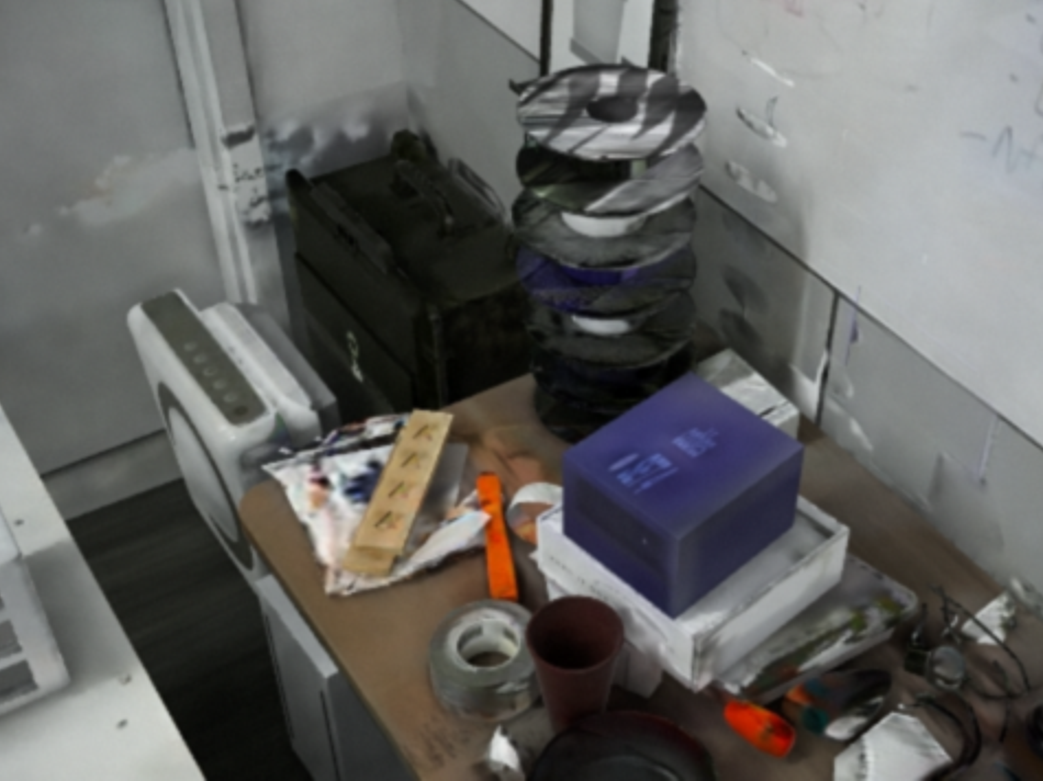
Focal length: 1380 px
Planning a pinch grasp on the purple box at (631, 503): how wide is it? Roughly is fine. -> 0.2 m
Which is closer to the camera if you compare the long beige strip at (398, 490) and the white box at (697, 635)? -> the white box
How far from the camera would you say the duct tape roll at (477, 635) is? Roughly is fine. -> 1.4 m
